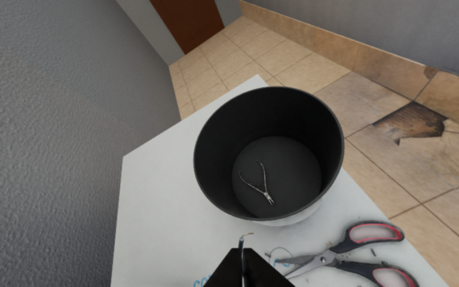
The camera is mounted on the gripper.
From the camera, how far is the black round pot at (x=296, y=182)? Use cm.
It's roughly 30.6 cm from the lens.
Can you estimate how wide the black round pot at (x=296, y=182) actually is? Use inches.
About 9.0 in.
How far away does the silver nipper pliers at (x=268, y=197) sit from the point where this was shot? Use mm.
I'd estimate 308 mm.
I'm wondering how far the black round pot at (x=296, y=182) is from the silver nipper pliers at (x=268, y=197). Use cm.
6.3 cm or so.
